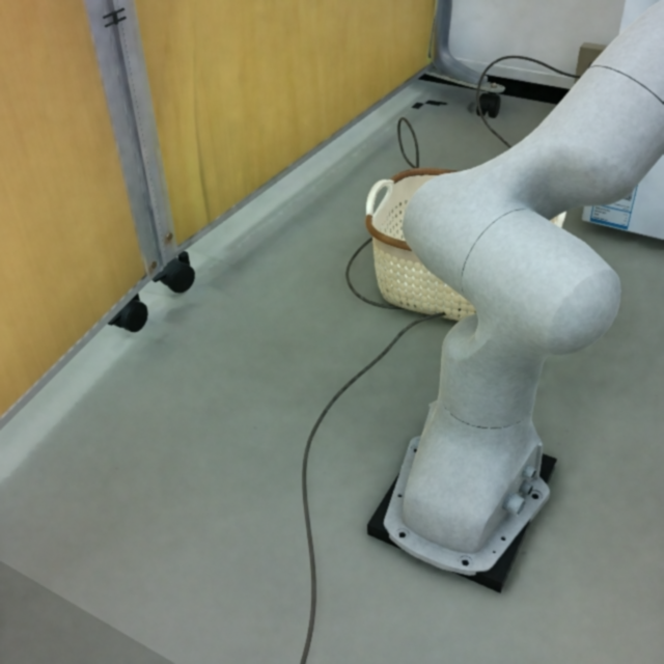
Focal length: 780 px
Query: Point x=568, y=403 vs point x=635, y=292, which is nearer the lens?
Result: point x=568, y=403
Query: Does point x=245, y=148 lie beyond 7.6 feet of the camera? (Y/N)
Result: N
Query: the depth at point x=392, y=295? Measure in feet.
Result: 4.1
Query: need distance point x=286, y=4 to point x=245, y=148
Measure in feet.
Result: 0.8
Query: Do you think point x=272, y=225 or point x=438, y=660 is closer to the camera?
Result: point x=438, y=660
